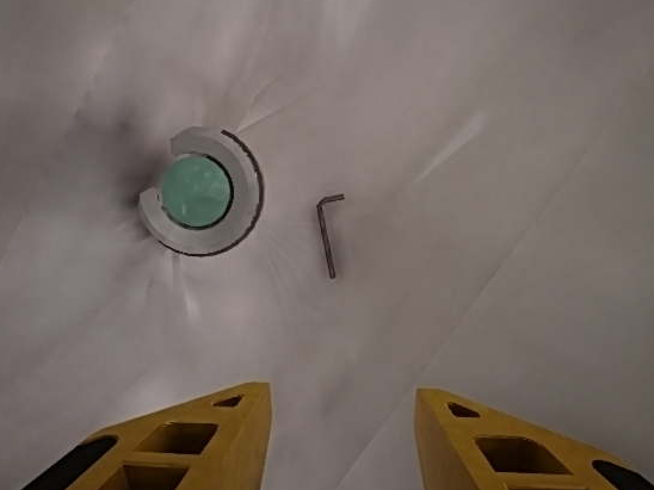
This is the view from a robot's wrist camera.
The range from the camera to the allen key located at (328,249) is 17.6 cm.
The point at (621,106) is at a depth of 14.4 cm.
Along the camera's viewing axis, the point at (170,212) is 17.2 cm out.
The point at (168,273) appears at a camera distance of 18.5 cm.
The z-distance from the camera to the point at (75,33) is 13.1 cm.
